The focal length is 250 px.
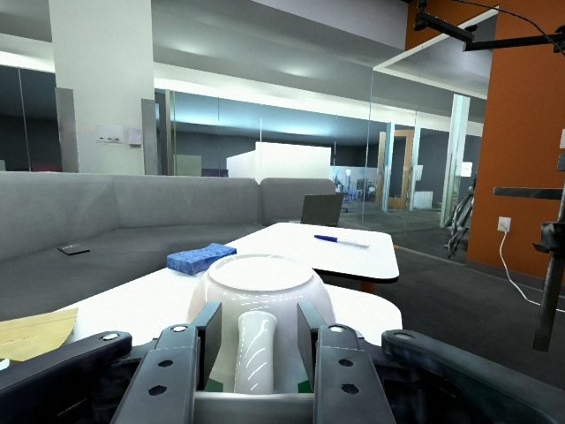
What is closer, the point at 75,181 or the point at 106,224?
the point at 75,181

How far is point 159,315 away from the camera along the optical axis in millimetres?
268

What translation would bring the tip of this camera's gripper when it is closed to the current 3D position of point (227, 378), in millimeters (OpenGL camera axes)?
(-18, -33, -6)

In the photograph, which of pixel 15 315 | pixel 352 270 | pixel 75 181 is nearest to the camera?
pixel 352 270

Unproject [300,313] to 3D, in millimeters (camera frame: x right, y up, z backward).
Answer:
(8, -46, -112)

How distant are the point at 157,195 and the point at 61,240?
0.574 m

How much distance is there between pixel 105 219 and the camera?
4.489 ft

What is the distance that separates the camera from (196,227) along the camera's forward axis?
160.1 cm

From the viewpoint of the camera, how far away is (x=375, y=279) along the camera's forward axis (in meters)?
0.410

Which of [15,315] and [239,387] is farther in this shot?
[15,315]

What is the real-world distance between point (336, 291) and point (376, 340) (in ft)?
0.343

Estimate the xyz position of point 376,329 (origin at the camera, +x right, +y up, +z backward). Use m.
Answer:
(0.098, -0.124, -0.268)

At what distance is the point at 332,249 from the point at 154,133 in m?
1.719

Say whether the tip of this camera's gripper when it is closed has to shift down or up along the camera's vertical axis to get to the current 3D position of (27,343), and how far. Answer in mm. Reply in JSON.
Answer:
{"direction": "down", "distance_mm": 51}

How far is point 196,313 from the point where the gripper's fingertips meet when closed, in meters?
0.049

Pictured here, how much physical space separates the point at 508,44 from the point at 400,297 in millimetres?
1434

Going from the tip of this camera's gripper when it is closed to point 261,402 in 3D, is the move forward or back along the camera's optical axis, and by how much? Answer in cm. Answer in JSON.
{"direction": "back", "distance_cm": 7.6}

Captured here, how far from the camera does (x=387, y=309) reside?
31.1 cm

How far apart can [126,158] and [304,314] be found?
199.2 cm

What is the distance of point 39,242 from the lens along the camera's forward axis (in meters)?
0.993

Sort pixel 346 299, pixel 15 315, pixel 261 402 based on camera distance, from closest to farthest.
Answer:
pixel 261 402
pixel 346 299
pixel 15 315

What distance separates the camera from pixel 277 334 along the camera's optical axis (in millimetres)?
135

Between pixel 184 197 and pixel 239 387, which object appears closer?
pixel 239 387

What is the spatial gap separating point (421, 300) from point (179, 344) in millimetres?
1977

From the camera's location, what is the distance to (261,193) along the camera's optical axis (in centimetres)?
198.5

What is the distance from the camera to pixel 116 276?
791mm

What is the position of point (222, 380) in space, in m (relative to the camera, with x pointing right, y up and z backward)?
(-0.032, -0.091, -0.130)
